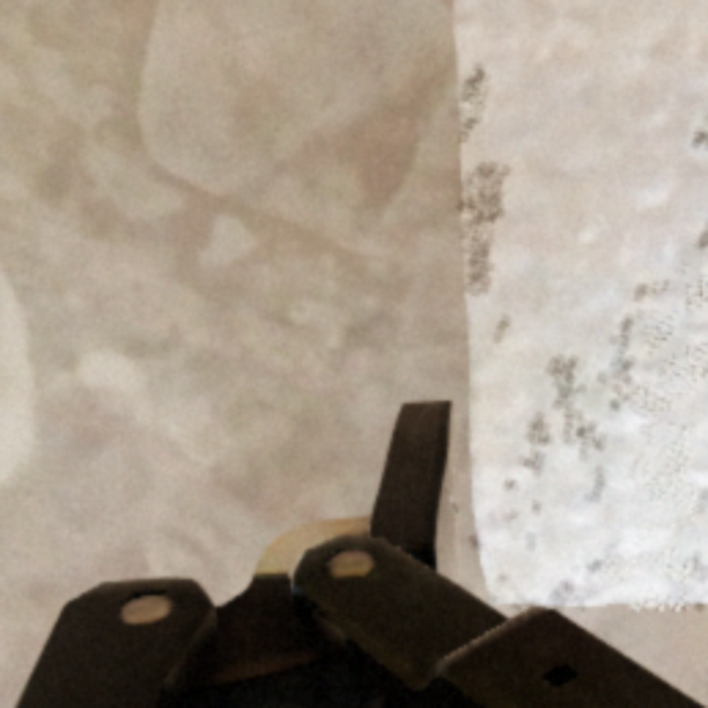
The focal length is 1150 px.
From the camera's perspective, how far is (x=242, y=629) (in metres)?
0.114

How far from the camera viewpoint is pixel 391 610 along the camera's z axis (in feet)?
0.342

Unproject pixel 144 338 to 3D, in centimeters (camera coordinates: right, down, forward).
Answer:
(-3.5, -0.3, 20.2)

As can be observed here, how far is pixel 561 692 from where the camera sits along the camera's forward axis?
3.35 inches

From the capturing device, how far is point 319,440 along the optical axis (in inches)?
8.02

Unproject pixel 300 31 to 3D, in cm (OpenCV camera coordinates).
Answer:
(-0.8, -5.1, 17.9)

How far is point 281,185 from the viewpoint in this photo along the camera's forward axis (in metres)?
0.189

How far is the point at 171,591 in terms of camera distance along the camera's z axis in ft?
0.365

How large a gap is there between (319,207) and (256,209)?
0.41 inches

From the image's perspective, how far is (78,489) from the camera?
0.702 feet

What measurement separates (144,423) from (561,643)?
12.9 cm

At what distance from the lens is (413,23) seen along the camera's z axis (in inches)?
6.94

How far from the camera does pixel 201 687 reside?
4.23 inches

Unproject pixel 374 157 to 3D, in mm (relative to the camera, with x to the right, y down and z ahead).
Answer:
(4, -32, 185)
